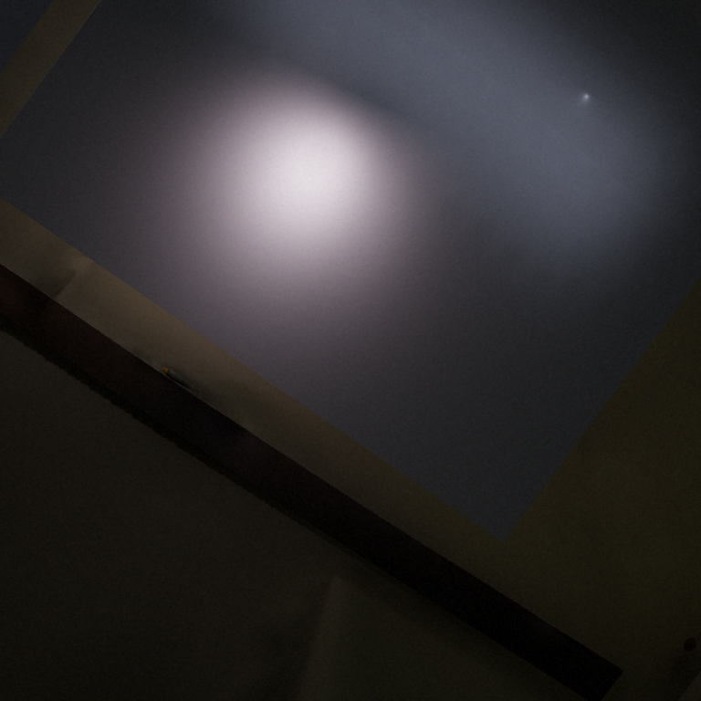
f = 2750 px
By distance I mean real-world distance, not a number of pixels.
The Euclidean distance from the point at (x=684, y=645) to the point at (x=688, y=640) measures 1 cm.
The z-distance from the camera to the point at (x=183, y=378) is 387 cm.
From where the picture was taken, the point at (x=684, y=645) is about 441 cm away.
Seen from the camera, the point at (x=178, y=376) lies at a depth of 387 cm.
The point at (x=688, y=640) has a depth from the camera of 441 cm.
